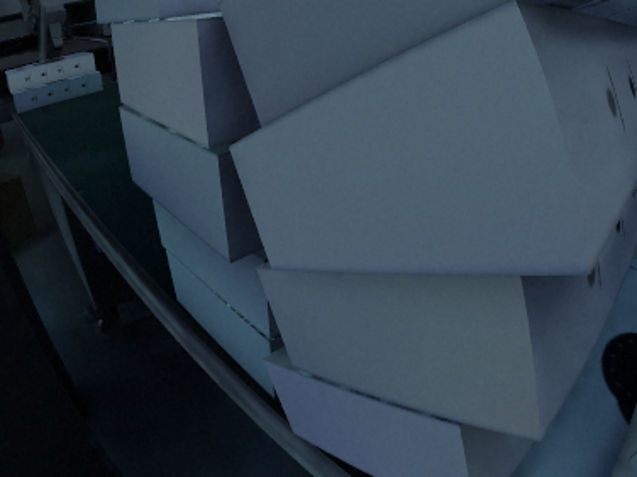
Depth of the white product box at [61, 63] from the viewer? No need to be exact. Roughly 23 in.
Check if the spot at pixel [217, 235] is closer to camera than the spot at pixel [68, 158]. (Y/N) Y
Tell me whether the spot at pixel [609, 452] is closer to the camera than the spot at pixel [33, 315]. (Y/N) Y
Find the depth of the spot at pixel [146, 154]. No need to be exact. Roughly 6 in from the viewpoint.
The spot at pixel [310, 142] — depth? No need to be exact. Around 3 in.
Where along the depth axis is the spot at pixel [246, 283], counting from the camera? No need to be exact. Close to 5 in.
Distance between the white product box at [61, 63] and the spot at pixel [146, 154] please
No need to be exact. About 25 in, straight-line.
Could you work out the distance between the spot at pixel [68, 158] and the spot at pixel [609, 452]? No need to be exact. About 18 in apart.
